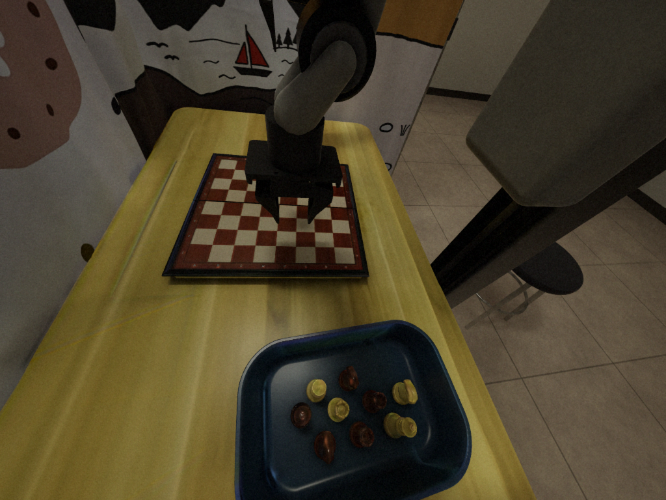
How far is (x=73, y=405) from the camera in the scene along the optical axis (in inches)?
10.05

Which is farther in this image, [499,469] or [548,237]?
[548,237]

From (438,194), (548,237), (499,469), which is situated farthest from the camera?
(438,194)

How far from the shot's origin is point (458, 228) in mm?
1650

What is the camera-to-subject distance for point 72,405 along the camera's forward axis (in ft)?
0.838

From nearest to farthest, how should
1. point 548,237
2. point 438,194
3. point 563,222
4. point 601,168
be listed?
1. point 601,168
2. point 563,222
3. point 548,237
4. point 438,194

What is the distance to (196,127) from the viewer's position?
2.040 feet

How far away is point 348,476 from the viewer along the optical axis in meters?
0.250

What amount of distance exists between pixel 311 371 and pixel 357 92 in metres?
0.327

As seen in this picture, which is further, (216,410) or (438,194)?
(438,194)

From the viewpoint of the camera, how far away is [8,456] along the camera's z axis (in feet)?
0.744

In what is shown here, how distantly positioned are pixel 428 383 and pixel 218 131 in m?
0.757

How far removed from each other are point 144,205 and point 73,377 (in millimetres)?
301

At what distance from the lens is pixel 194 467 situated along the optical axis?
0.788 ft

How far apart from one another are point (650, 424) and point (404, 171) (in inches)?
78.14

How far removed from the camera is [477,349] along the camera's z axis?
3.699ft

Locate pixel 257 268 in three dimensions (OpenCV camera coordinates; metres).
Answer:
(-0.124, 0.030, 0.363)

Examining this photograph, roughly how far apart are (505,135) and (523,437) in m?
1.279

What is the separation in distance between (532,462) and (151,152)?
5.528 feet

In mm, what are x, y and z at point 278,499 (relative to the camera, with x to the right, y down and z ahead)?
(-57, 257, 228)

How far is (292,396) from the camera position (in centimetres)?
28.7

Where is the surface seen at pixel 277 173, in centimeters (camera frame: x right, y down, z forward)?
(-5.8, -8.0, 23.1)

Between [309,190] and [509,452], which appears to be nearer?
[309,190]
